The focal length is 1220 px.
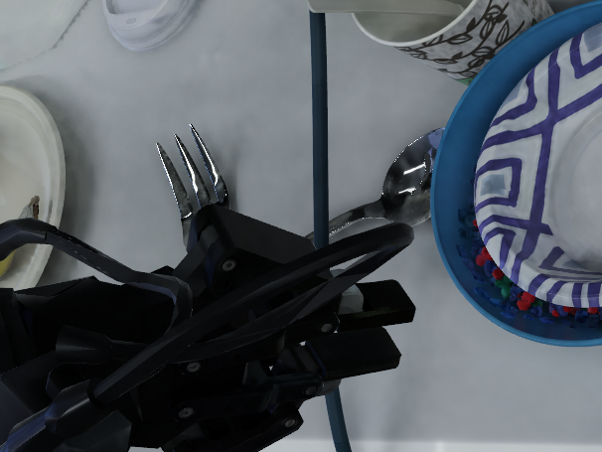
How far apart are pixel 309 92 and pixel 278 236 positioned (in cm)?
33.3

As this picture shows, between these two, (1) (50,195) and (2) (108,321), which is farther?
(1) (50,195)

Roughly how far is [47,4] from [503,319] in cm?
54.4

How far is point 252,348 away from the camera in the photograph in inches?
18.59

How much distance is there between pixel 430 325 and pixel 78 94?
376mm

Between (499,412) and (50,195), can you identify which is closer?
(499,412)

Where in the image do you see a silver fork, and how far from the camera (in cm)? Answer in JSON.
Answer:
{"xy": [175, 184], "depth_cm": 82.3}

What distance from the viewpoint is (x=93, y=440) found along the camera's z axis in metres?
0.35

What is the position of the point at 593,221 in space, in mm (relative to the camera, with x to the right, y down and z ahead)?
(141, -2, 584)

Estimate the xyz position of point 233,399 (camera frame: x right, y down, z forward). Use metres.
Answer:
(-0.027, 0.069, 0.487)

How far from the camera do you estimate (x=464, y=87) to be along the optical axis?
721mm

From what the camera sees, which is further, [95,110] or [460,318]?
[95,110]

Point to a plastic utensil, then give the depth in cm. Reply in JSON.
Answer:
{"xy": [440, 7], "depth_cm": 65.5}

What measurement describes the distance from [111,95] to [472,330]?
0.37 meters

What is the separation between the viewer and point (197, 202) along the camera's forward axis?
825 millimetres

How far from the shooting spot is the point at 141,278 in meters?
0.36

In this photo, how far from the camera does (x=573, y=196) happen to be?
0.60 meters

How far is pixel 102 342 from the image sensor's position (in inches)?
13.62

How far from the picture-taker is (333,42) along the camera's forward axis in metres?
0.79
